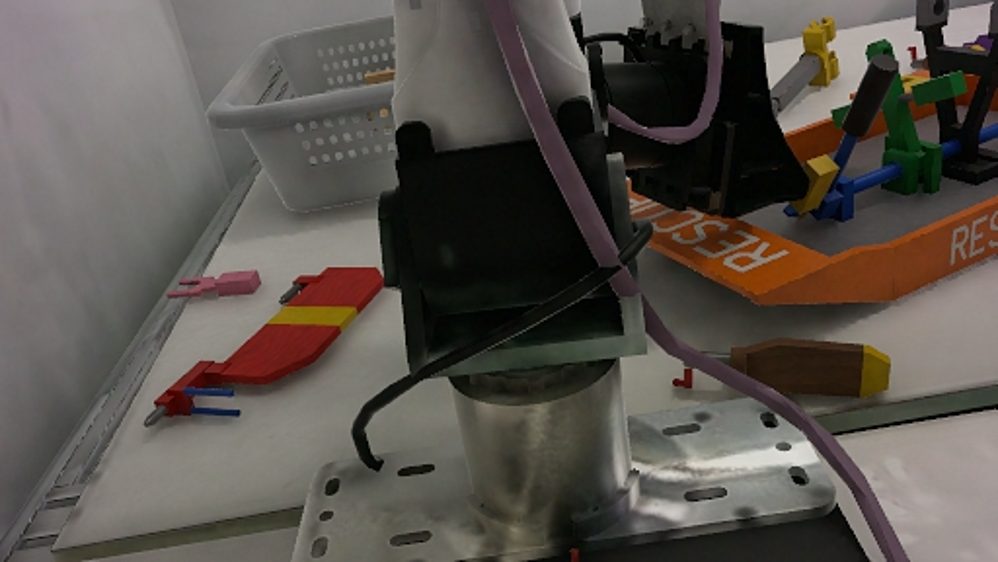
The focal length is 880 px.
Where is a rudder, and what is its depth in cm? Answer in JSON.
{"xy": [326, 297], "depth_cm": 59.9}
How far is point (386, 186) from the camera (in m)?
0.768
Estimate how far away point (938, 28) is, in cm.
59.8
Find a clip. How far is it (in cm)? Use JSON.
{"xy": [227, 285], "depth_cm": 64.2}
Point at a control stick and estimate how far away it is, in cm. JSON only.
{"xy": [880, 77], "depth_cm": 48.9}
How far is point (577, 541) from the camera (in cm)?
31.1
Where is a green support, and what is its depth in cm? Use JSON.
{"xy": [936, 88], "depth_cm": 55.3}
